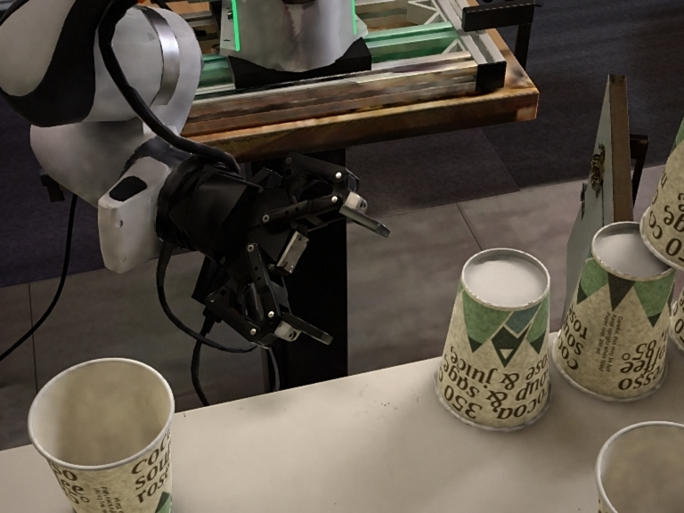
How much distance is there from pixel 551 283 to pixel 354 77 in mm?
968

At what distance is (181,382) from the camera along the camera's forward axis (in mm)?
1968

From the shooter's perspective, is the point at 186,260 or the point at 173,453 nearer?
the point at 173,453

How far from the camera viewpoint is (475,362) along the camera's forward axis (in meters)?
0.756

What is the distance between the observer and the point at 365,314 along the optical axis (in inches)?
82.32

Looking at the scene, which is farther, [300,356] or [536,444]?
[300,356]

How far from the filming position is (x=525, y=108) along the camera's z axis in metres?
1.351

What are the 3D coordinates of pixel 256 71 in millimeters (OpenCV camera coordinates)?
(-103, -221, 1274)

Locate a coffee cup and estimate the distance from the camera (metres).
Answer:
(476, 357), 0.752 metres

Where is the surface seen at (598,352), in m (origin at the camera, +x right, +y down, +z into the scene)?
(0.189, 0.071, 0.786)

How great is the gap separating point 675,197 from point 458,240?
152.6 cm

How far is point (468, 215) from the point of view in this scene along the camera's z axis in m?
2.309

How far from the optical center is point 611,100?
1.176 metres

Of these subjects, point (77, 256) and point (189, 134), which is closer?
point (189, 134)

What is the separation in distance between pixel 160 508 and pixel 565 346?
12.88 inches

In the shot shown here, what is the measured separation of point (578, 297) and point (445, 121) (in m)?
0.584

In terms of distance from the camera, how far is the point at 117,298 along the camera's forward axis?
7.004ft

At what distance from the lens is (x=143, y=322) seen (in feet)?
6.836
